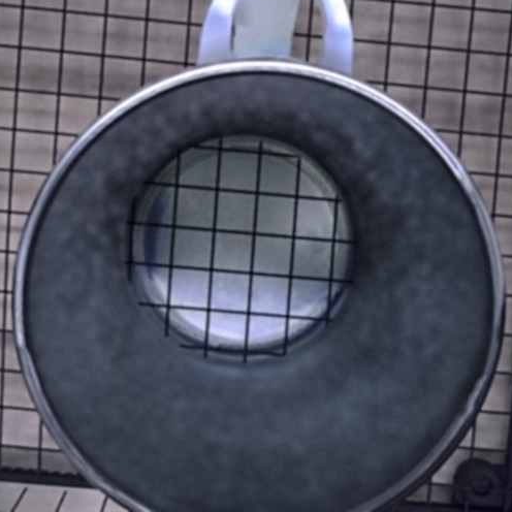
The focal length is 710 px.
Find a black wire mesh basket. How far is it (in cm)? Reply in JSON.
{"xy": [499, 479], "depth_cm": 23.0}
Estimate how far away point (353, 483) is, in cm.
13.6
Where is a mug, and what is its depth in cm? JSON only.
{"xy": [409, 260], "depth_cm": 17.4}
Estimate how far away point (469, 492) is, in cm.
22.8
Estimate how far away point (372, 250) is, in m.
0.211
